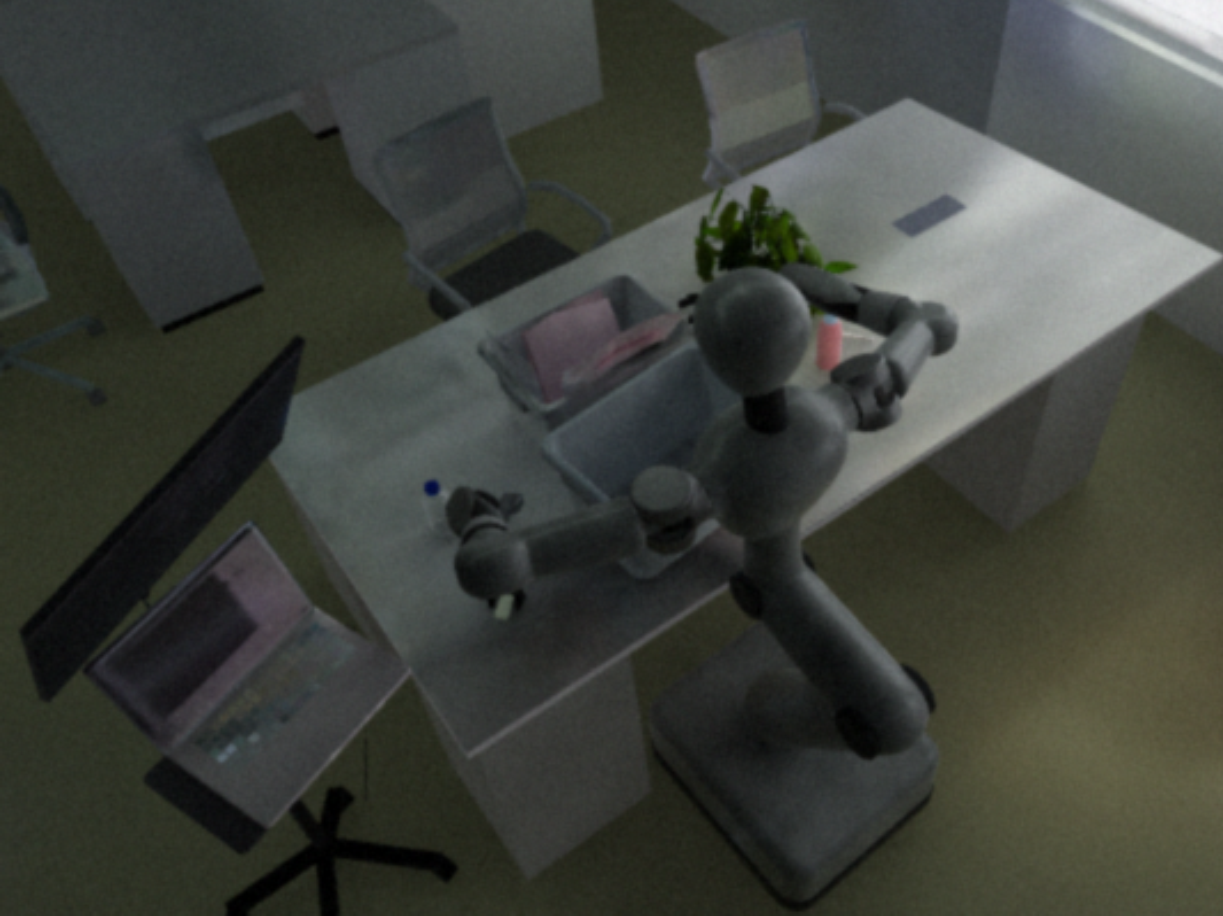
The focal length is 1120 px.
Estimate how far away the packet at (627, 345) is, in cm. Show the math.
Physical size: about 32.2 cm
Endpoints: (562, 381), (687, 313)
Size in pixels = sqrt((687 - 562)^2 + (381 - 313)^2) = 142 px
Depth = focal length * physical size / size in pixels = 1120 * 32.2 / 142 = 254.0 cm
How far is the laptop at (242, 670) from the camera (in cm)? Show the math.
Physical size: about 39.2 cm
Endpoints: (162, 595), (334, 756)
Size in pixels = sqrt((334 - 162)^2 + (756 - 595)^2) = 236 px
Depth = focal length * physical size / size in pixels = 1120 * 39.2 / 236 = 186.0 cm
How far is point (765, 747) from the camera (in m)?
2.60
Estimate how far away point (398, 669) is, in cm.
202.9
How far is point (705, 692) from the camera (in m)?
2.70
